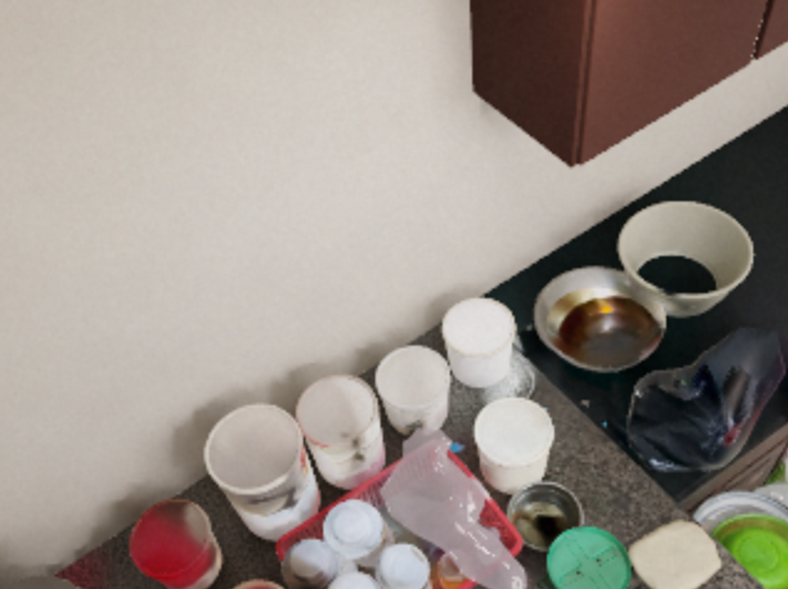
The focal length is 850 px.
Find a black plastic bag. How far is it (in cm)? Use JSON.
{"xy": [722, 398], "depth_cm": 191.5}
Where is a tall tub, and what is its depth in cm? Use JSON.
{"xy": [264, 441], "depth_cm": 188.4}
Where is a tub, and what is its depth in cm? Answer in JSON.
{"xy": [505, 428], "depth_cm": 195.6}
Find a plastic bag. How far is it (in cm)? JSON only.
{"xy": [441, 498], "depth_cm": 188.4}
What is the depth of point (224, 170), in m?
1.613
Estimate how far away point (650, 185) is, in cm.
256.7
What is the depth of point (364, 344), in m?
2.269
